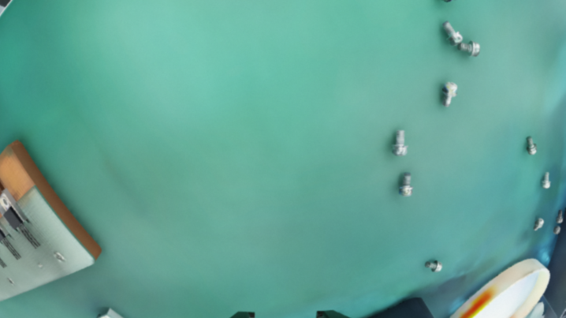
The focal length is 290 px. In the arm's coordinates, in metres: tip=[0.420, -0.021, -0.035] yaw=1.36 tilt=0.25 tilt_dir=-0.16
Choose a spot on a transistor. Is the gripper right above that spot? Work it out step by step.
Transistor: at (16, 222)
Spot straight below the gripper: (275, 237)
Error right in the image ≈ -0.115 m
Error up in the image ≈ 0.000 m
Image right, in the arm's axes = (cos(yaw), sin(yaw)) = (cos(1.36), sin(1.36)) = (0.209, 0.978)
Image up, in the arm's axes = (-sin(yaw), cos(yaw)) = (-0.978, 0.209)
Move = error right · image right + error up · image up = -0.115 · (0.209, 0.978) + 0.000 · (-0.978, 0.209) = (-0.024, -0.112) m
Target = tip + move = (0.420, -0.021) + (-0.024, -0.112) = (0.396, -0.133) m
Distance to move = √((-0.024)² + (-0.112)²) = 0.115 m
Lined up (within 0.02 m)? 0.115 ≥ 0.02, so no
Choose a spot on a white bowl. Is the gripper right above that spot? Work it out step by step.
White bowl: at (505, 293)
Spot straight below the gripper: (275, 237)
Error right in the image ≈ 0.165 m
Error up in the image ≈ -0.081 m
Image right, in the arm's axes = (cos(yaw), sin(yaw)) = (cos(1.36), sin(1.36)) = (0.209, 0.978)
Image up, in the arm's axes = (-sin(yaw), cos(yaw)) = (-0.978, 0.209)
Move = error right · image right + error up · image up = 0.165 · (0.209, 0.978) + (-0.081) · (-0.978, 0.209) = (0.114, 0.144) m
Target = tip + move = (0.420, -0.021) + (0.114, 0.144) = (0.534, 0.123) m
Distance to move = √(0.114² + 0.144²) = 0.184 m
Lined up (within 0.02 m)? 0.184 ≥ 0.02, so no
